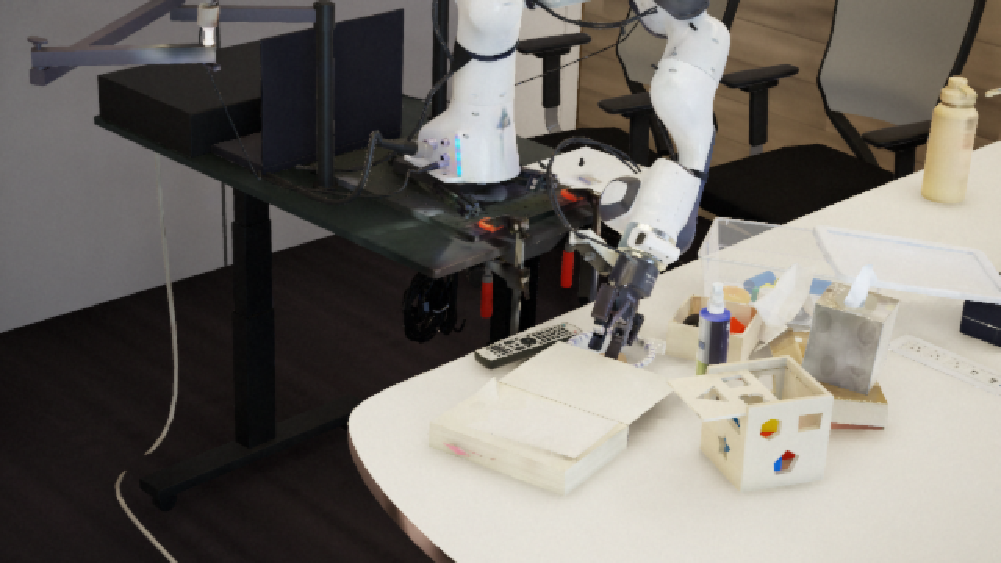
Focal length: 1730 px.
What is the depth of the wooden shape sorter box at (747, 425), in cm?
273.2
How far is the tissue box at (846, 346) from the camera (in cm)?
280.6
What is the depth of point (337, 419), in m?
4.09
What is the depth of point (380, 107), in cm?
339.8
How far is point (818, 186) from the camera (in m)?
4.49
